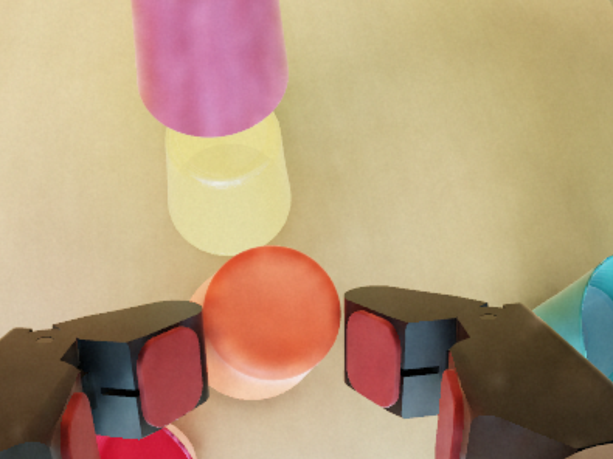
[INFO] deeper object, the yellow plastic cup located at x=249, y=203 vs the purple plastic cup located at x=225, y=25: The yellow plastic cup
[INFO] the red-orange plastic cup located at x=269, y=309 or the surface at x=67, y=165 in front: The red-orange plastic cup located at x=269, y=309
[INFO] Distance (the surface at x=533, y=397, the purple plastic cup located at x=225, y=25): 149 mm
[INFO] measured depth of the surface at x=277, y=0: 176 mm
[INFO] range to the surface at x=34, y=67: 312 mm
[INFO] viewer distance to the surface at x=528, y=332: 136 mm
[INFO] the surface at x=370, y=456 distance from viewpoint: 261 mm
